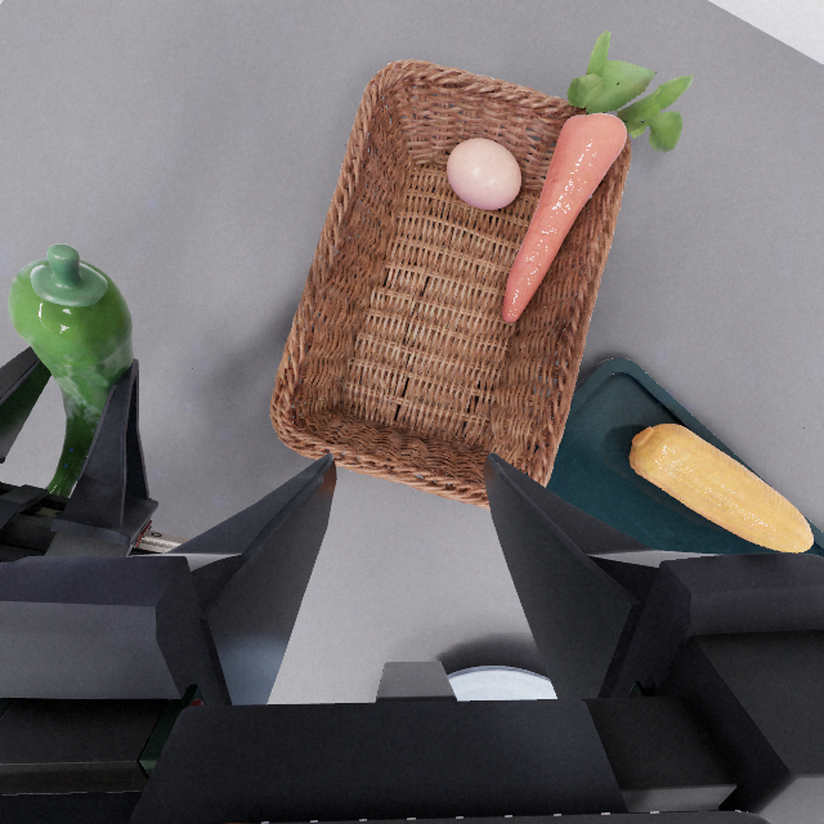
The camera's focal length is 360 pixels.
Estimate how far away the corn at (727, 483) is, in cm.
25.7
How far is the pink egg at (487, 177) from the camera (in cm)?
26.3
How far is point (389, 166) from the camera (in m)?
0.285
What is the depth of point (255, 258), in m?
0.315
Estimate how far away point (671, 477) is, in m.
0.260
